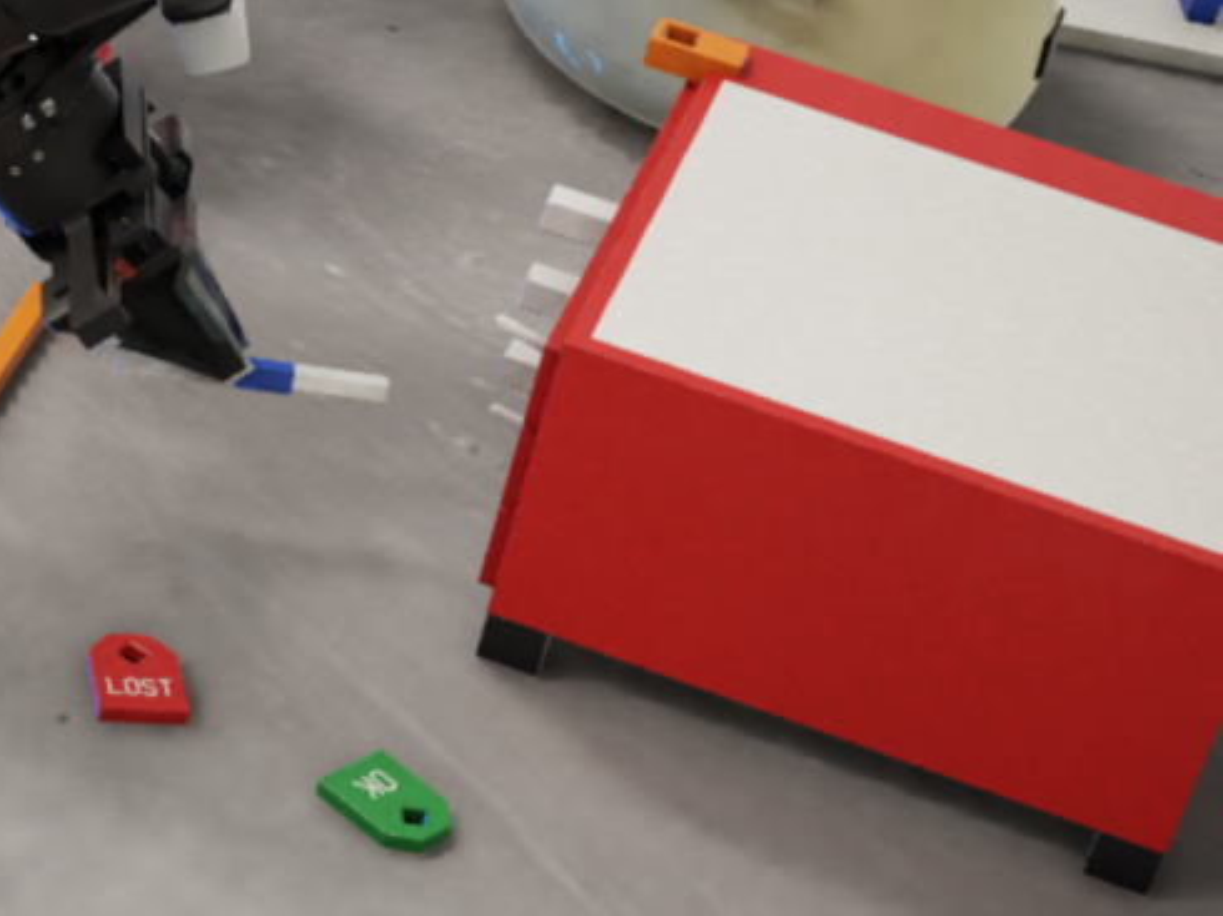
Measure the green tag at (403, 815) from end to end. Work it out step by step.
Real span ≈ 4.1 cm
Opposite edges: (344, 768), (438, 843)
Span in the image = sqrt((438 - 344)^2 + (843 - 768)^2) = 120 px
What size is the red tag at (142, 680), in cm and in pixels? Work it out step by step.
Real span ≈ 3.1 cm
Opposite edges: (89, 680), (182, 680)
Span in the image = 182 - 89 = 93 px
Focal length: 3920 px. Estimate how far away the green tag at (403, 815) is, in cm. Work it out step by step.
Distance from the camera = focal length * real span / span in the image = 3920 * 4.1 / 120 = 133.9 cm
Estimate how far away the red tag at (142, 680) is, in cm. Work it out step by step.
Distance from the camera = focal length * real span / span in the image = 3920 * 3.1 / 93 = 130.7 cm
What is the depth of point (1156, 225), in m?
1.430
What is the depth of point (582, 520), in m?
1.312
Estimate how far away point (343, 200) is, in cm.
159.6
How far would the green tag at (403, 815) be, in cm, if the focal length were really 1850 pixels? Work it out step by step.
Distance from the camera = focal length * real span / span in the image = 1850 * 4.1 / 120 = 63.2 cm
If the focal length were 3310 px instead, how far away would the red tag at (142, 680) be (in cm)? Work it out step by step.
Distance from the camera = focal length * real span / span in the image = 3310 * 3.1 / 93 = 110.3 cm
